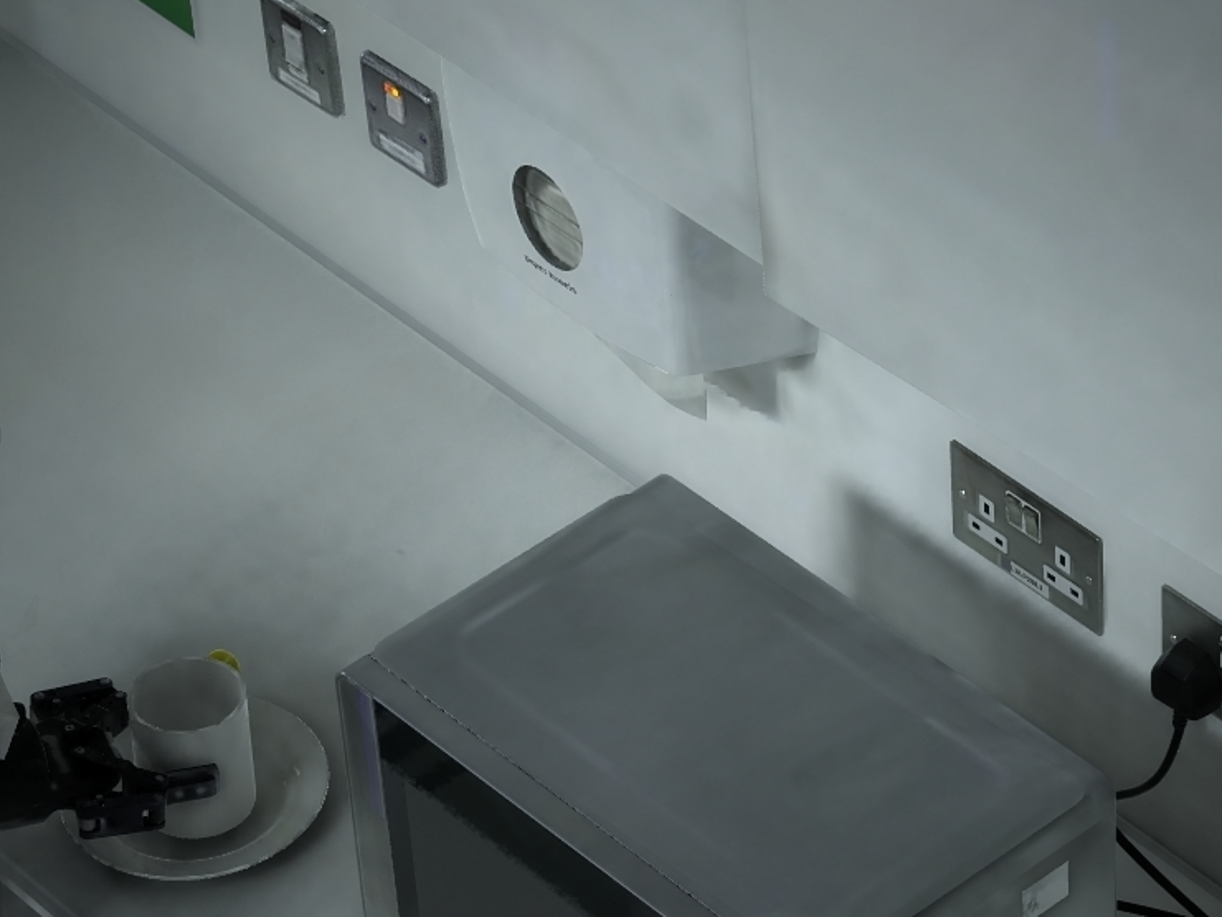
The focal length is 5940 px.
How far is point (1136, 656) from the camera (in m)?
3.982
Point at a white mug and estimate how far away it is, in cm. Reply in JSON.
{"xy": [161, 706], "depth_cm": 411.0}
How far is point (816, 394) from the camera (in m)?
4.141
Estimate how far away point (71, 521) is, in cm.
438.5
